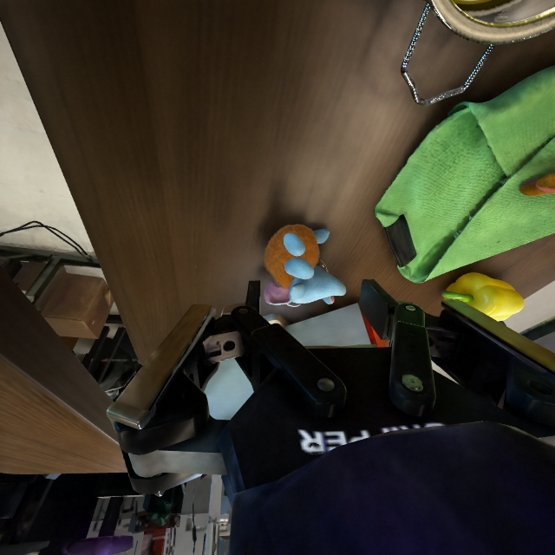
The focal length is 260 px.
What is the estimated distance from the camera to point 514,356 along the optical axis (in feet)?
0.296

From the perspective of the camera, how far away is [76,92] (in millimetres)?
129

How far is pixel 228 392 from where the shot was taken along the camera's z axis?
0.271 m

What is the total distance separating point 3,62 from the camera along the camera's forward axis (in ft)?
2.097

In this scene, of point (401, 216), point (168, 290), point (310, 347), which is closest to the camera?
point (310, 347)

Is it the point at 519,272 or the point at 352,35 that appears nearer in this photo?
the point at 352,35

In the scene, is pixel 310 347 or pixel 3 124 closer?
pixel 310 347

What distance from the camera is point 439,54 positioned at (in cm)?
12.5

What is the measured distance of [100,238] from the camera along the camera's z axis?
0.656 ft

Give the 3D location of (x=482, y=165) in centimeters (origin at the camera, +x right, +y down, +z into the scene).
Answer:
(13.2, -7.2, 16.4)

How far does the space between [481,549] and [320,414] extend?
4.4cm

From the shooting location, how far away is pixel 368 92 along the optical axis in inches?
5.33

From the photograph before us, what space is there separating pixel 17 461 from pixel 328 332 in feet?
0.942

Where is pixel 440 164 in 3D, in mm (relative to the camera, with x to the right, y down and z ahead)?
(103, -71, 161)

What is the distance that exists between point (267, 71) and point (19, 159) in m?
1.103

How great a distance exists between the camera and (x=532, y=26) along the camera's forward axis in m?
0.096

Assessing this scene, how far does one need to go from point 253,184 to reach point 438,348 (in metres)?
0.142
